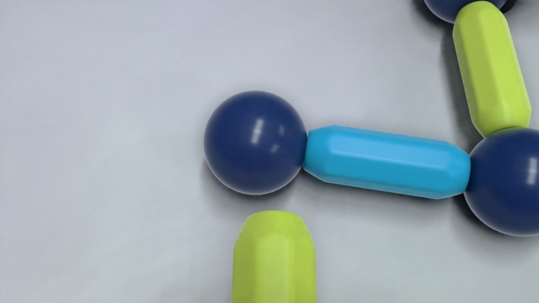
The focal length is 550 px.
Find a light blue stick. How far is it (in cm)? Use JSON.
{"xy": [329, 159], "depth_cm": 17.3}
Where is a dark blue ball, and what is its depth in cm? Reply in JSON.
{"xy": [259, 136], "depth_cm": 16.7}
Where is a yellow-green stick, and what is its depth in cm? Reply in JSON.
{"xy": [486, 93], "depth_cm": 18.3}
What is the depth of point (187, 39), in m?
0.225
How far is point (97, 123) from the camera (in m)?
0.208
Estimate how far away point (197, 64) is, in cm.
21.9
